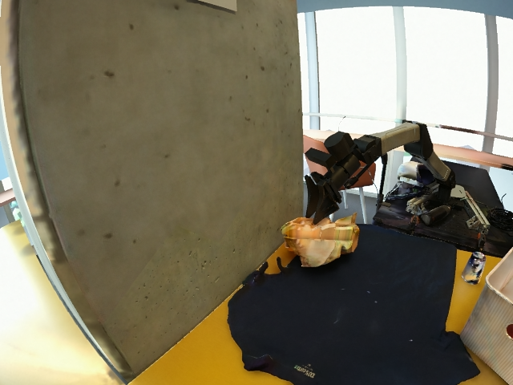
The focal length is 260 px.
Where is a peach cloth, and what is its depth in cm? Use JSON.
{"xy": [318, 244], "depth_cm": 61.6}
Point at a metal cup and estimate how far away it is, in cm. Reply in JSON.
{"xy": [472, 273], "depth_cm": 50.6}
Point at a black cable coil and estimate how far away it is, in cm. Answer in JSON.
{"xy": [503, 216], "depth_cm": 76.4}
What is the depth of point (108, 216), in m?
0.325
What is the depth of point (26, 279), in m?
0.611
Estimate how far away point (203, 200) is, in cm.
48.7
